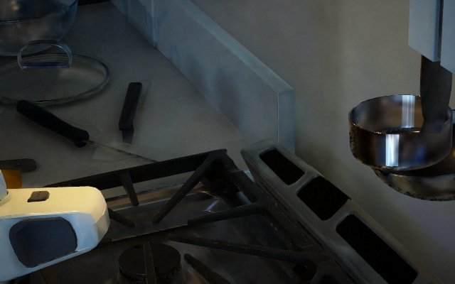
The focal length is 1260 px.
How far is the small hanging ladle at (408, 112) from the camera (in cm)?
62.4
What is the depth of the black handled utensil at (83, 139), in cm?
155.6
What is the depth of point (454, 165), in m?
0.651
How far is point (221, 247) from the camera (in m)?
1.255
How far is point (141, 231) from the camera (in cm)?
141.7
